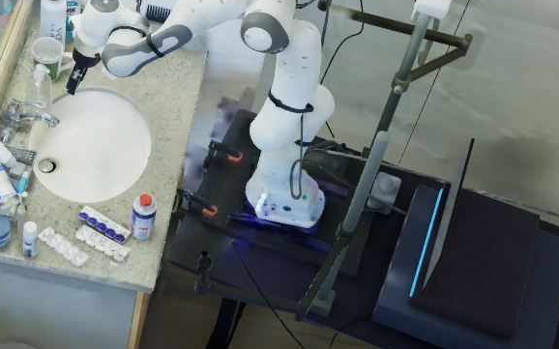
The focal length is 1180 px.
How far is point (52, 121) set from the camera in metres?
3.309

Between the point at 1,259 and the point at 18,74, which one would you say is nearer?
the point at 1,259

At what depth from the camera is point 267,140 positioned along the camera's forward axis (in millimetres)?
2971

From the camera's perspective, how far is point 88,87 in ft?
11.470

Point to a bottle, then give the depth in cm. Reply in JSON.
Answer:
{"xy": [144, 220], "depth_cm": 313.5}

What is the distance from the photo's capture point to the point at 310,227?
10.786 ft

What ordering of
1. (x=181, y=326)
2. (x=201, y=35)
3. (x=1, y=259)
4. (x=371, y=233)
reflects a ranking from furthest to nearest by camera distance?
(x=181, y=326), (x=201, y=35), (x=371, y=233), (x=1, y=259)

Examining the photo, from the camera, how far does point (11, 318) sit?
341.7 cm

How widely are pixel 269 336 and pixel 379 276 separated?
0.950m

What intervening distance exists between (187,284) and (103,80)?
0.970 meters

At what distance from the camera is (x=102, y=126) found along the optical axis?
355.6 cm

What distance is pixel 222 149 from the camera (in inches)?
133.71

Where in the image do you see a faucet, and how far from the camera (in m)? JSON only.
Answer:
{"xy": [11, 112], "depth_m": 3.286}

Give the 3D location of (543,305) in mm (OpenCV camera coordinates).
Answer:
(712, 353, 3201)

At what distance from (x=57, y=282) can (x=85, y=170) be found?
1.332 feet

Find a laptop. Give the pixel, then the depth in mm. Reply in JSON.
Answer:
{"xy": [466, 266], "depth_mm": 3169}

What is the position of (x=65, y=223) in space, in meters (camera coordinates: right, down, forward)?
(-0.582, 0.134, 3.192)

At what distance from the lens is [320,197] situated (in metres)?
3.330

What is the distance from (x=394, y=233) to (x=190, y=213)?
58.6 centimetres
